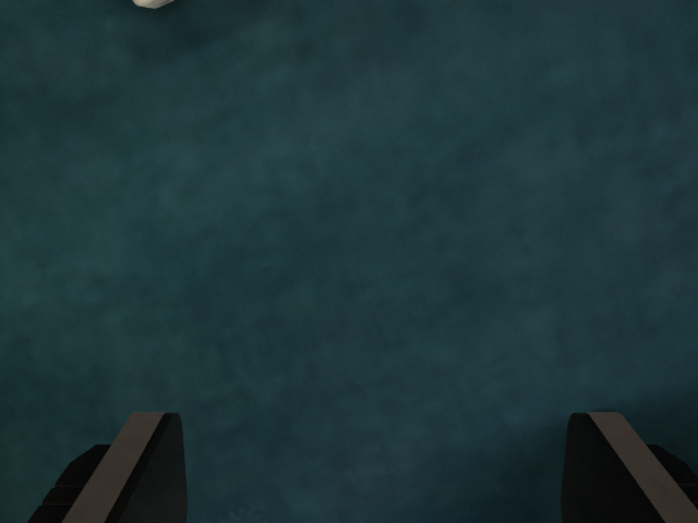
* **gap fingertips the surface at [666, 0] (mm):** 255
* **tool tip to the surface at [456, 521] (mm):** 261
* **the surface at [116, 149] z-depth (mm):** 301
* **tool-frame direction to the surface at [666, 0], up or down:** up
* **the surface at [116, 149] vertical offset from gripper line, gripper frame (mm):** up 27
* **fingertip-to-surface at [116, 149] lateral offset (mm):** left 104
